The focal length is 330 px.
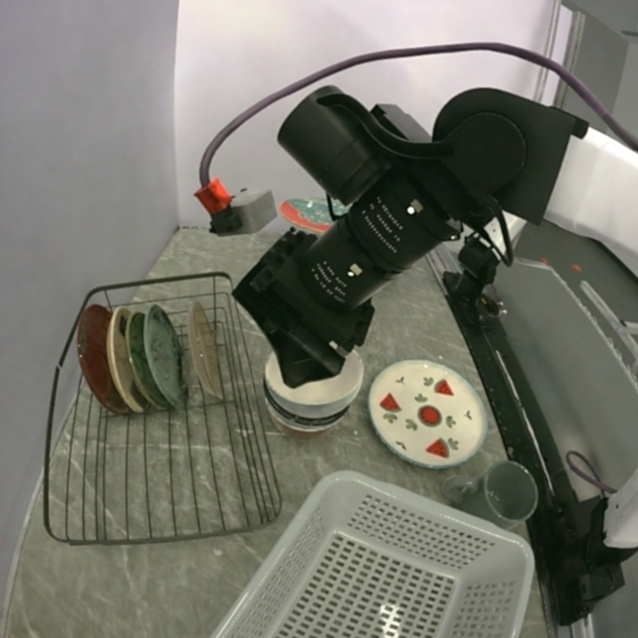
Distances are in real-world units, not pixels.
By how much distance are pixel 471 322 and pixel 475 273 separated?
0.105m

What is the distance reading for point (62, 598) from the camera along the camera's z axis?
0.709ft

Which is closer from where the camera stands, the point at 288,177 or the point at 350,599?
the point at 350,599

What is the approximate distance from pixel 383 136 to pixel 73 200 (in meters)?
0.506

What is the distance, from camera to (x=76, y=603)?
0.718 feet

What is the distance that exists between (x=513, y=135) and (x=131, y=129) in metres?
0.692

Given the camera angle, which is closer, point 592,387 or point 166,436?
point 166,436

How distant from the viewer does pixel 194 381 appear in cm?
50.7

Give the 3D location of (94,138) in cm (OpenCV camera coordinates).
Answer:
(-37.8, -30.6, 41.8)

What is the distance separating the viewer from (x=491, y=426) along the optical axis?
0.503 m

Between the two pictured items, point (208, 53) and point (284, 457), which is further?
point (208, 53)

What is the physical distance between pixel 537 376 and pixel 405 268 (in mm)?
588

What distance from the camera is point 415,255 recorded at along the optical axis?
0.644ft

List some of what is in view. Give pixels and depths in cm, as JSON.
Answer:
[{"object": "dark wire dish rack", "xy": [185, 537], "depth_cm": 23.9}, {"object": "light grey plastic bin", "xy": [328, 496], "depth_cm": 31.5}, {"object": "white plate", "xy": [433, 394], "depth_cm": 53.1}, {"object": "grey green mug", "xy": [516, 487], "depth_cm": 36.7}]

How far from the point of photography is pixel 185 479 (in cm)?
38.5

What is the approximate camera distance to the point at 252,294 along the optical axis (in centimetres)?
22.5

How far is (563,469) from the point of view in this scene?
17.08 inches

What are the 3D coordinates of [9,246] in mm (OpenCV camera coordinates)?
(-391, -91, 287)
